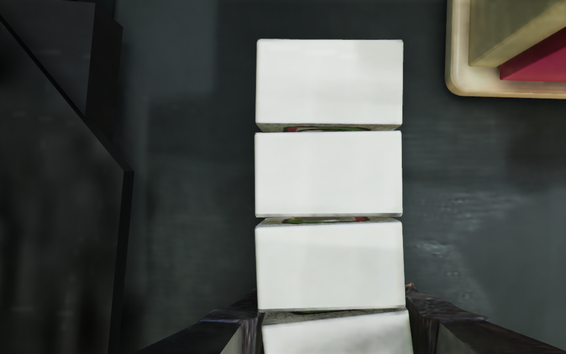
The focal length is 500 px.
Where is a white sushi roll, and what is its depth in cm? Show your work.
Location: (341, 176)
Edge pixels: (254, 174), (401, 173)
Apparent size = sqrt((401 - 254)**2 + (174 - 173)**2) = 147 px
Real size ~ 3.6 cm
Depth = focal length * real size / apparent size = 500 * 3.6 / 147 = 12.2 cm
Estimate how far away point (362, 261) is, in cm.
12.2
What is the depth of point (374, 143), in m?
0.12
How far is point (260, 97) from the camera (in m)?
0.12
